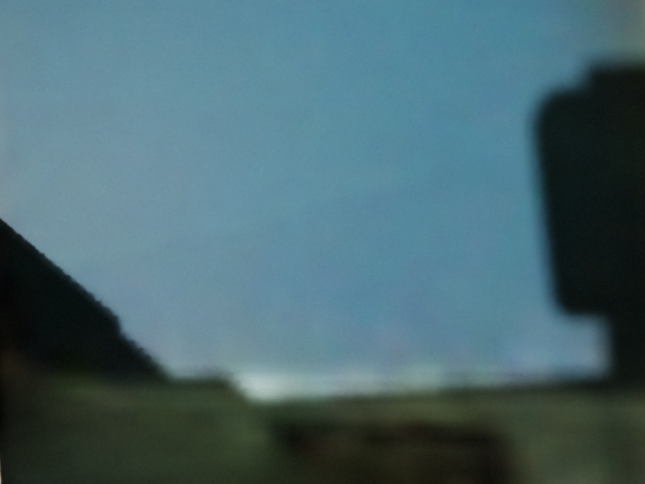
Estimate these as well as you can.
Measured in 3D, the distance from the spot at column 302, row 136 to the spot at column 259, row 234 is one centimetre.
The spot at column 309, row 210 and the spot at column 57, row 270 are three centimetres apart.
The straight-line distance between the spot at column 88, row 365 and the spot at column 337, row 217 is three centimetres.
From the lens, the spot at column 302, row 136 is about seven centimetres away.
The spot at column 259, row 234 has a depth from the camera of seven centimetres.
